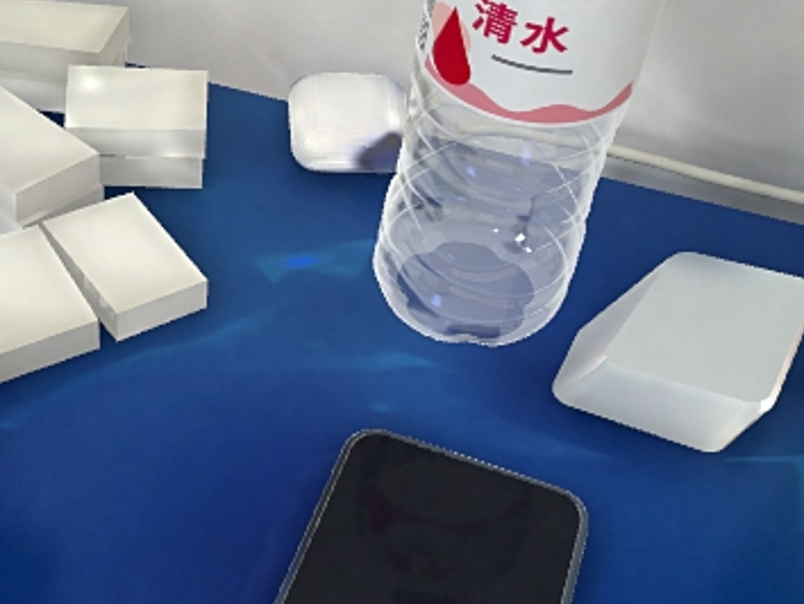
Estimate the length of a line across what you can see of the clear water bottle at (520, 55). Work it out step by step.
Actual size ≈ 6.6 cm
Edges: (418, 35), (638, 79)
Apparent size = sqrt((638 - 418)^2 + (79 - 35)^2) = 224 px
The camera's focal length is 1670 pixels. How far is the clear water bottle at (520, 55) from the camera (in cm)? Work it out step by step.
Distance from the camera = focal length * actual size / apparent size = 1670 * 6.6 / 224 = 49.2 cm
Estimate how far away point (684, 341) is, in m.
0.55
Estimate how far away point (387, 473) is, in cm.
50.8
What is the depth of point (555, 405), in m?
0.55
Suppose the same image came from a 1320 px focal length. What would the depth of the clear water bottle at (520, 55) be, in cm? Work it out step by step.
Distance from the camera = focal length * actual size / apparent size = 1320 * 6.6 / 224 = 38.9 cm
